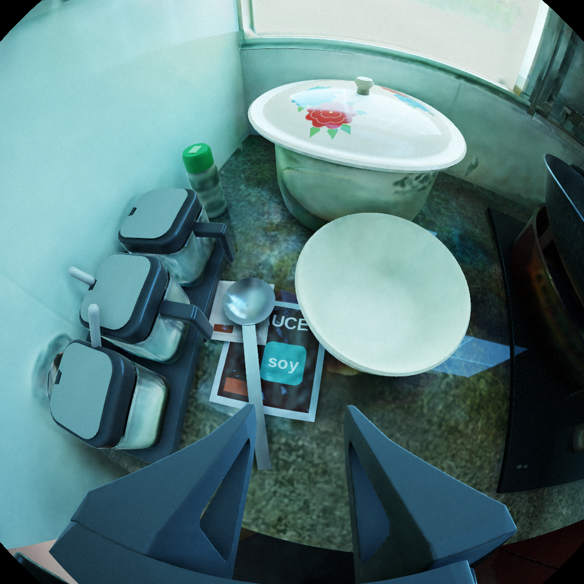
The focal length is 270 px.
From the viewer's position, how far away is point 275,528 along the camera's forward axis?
17.6cm

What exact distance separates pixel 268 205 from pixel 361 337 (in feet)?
0.741

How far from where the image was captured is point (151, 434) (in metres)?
0.186

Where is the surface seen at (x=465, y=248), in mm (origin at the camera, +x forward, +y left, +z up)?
(326, -252, 63)

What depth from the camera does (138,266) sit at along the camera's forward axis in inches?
7.80

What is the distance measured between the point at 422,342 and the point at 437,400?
0.225ft

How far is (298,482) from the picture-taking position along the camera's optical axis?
0.200m

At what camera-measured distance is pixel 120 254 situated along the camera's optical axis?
0.206m

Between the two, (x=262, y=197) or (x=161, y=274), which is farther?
(x=262, y=197)

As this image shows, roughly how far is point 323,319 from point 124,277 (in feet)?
0.616

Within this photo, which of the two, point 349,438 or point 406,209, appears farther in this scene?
point 406,209

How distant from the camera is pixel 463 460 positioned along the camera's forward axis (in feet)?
0.643

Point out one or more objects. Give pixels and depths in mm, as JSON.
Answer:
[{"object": "white bowl", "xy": [360, 315], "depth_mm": 272}, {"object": "steel ladle", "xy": [244, 303], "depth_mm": 276}, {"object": "spice box", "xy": [137, 303], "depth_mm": 183}, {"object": "enamel pot lid", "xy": [336, 108], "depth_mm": 219}, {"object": "black hob", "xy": [542, 391], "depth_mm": 211}]

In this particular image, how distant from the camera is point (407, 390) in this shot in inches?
9.41

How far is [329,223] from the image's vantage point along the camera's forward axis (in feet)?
0.791

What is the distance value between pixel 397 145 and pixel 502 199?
376mm

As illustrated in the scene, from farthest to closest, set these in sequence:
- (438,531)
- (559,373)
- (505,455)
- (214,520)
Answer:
(559,373) → (505,455) → (214,520) → (438,531)

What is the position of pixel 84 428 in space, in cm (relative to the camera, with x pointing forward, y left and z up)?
(13.2, 15.0, -9.9)
